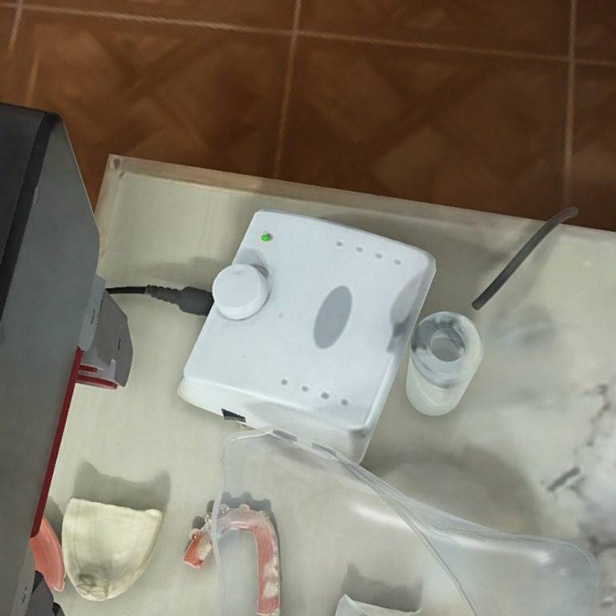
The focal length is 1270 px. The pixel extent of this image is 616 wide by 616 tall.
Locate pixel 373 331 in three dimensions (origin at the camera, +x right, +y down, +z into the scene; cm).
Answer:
(3.6, 1.3, 70.6)

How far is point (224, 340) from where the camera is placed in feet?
2.365

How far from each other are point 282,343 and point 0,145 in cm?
38.4

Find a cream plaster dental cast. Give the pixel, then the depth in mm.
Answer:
[116, 557], 725 mm

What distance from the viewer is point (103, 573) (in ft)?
2.359

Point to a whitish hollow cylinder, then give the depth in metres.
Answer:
(442, 374), 0.693 metres

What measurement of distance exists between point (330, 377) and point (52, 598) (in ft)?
0.802

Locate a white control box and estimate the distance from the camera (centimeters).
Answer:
[326,307], 71.2 centimeters

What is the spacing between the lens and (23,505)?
1.295ft

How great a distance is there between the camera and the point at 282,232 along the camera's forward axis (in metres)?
0.742

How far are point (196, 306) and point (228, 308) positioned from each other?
0.176ft

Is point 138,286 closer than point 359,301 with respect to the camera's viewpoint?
No

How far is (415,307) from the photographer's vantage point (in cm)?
71.4

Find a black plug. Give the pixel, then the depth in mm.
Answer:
(201,302), 766 mm

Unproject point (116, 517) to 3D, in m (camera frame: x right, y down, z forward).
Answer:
(-0.110, 0.120, 0.730)

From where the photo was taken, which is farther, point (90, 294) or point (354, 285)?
point (354, 285)

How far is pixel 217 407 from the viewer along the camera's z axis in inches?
29.66

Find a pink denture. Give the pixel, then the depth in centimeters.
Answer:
(198, 542), 73.6 centimeters

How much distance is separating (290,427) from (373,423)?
60 mm

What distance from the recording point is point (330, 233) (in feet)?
2.397

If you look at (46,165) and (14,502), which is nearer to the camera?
(46,165)

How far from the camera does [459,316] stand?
0.705 meters
